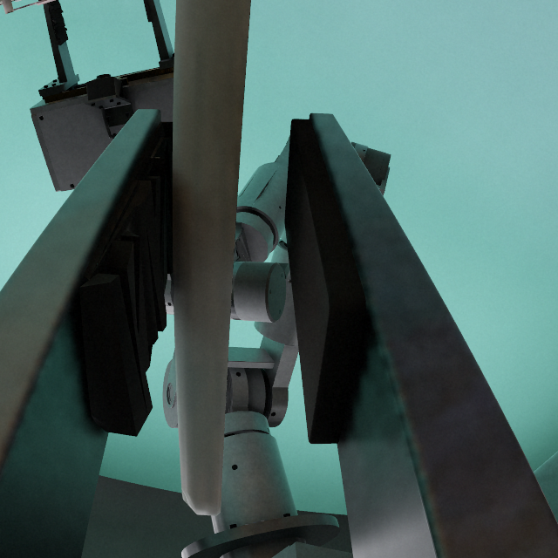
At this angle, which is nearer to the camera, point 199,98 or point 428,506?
point 428,506

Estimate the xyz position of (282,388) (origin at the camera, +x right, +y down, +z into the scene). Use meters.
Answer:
(0.005, 0.172, 0.841)

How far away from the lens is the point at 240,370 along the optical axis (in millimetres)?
821

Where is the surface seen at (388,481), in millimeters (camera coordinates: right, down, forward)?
(7, 14, 35)

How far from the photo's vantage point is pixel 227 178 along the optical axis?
0.199 feet

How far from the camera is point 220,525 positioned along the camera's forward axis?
678 mm

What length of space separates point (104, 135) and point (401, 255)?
435 mm

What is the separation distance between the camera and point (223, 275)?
6.9 centimetres

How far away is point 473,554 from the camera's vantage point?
0.97 inches

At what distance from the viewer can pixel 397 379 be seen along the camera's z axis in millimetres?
36

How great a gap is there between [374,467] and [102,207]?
0.036 meters

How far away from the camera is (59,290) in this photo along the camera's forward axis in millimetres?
41

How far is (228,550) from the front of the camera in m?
0.643

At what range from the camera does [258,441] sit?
0.745 m

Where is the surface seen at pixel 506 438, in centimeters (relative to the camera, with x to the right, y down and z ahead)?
(1.4, 1.0, 3.1)

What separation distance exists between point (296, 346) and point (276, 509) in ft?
0.825

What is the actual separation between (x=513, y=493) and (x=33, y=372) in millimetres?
31
